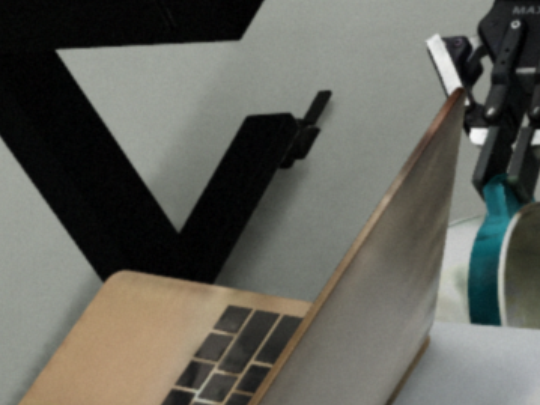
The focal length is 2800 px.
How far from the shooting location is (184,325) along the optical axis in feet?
4.81

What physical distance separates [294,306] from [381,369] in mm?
131

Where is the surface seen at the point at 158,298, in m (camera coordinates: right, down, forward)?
(-0.059, 0.051, 1.491)

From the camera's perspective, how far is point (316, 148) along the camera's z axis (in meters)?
2.98

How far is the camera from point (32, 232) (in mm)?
3084

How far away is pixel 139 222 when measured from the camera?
2.74 meters

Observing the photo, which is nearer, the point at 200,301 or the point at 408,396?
the point at 408,396

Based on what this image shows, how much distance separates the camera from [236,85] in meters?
3.13

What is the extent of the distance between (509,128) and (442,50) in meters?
0.06

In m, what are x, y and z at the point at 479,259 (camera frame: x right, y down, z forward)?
(0.111, 0.030, 1.475)

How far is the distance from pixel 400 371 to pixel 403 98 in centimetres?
163.3

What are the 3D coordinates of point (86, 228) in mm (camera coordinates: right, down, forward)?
(-177, 25, 2715)

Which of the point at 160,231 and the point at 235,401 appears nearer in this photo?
the point at 235,401

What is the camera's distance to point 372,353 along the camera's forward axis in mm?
1282

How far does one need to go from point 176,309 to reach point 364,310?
0.27 metres

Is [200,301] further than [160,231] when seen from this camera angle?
No

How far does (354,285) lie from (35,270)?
186.9 cm

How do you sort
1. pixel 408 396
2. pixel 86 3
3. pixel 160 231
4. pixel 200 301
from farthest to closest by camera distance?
pixel 160 231 → pixel 86 3 → pixel 200 301 → pixel 408 396

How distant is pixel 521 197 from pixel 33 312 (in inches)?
60.53

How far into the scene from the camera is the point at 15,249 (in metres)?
3.07

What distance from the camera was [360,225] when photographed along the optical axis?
285.9 cm

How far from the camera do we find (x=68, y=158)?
266.1 cm

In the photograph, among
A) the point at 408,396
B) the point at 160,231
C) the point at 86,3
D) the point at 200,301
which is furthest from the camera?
the point at 160,231
